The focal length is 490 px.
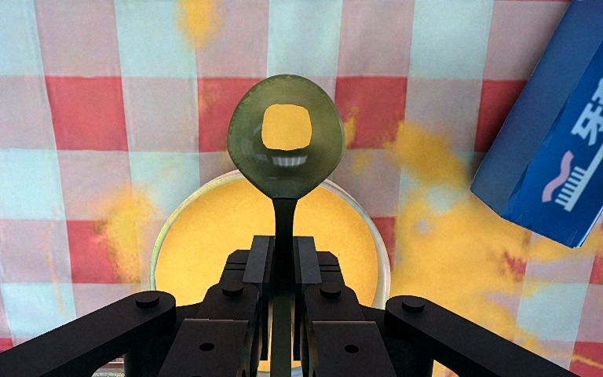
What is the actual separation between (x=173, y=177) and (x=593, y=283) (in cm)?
25.7

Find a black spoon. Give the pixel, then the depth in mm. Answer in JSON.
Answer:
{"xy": [285, 131], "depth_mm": 148}

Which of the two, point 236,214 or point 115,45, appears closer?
point 236,214

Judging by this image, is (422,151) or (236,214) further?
(422,151)

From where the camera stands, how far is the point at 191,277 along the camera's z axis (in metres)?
0.23

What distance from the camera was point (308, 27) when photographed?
0.24 m

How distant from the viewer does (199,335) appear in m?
0.09

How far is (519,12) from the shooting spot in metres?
0.25

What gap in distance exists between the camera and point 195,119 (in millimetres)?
260

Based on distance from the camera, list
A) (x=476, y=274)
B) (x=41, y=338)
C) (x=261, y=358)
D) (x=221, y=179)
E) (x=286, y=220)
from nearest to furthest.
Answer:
(x=41, y=338)
(x=261, y=358)
(x=286, y=220)
(x=221, y=179)
(x=476, y=274)

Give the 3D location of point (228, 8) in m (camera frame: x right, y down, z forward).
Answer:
(-0.037, -0.090, 0.242)

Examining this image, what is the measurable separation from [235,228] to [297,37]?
0.330 feet

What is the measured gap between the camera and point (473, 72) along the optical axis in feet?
0.84

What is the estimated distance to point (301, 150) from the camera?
0.496ft

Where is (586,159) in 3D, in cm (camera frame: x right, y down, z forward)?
(13.1, -1.4, 22.3)

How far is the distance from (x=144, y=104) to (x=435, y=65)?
0.510ft

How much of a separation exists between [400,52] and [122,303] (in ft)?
0.65

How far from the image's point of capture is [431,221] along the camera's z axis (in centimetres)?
28.1
